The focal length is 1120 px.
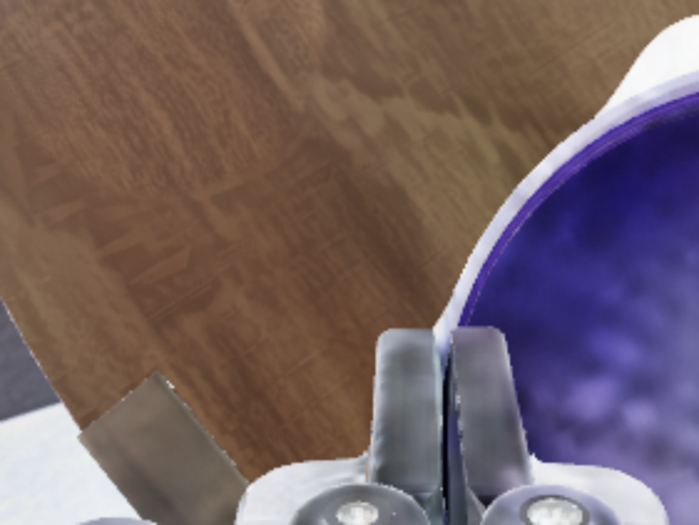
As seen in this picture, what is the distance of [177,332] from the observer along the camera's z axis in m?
0.32

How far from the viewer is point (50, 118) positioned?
32.9cm

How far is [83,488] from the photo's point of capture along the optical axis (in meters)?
1.02

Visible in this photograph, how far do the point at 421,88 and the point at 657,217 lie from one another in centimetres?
18.7

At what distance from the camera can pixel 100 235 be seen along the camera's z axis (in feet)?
1.06

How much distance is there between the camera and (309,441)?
12.35 inches

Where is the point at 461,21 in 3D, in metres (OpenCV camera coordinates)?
(0.033, -0.070, 0.326)

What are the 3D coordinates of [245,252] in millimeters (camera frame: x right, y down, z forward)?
(-30, -3, 321)

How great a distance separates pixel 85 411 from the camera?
1.043 ft

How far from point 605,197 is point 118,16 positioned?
221 mm

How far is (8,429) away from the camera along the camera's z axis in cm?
103.0

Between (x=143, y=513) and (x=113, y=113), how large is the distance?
115 mm

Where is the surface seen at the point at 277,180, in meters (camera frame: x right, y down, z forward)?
(-0.020, -0.023, 0.323)

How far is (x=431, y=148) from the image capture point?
0.32m

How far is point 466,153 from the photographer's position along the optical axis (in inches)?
12.66
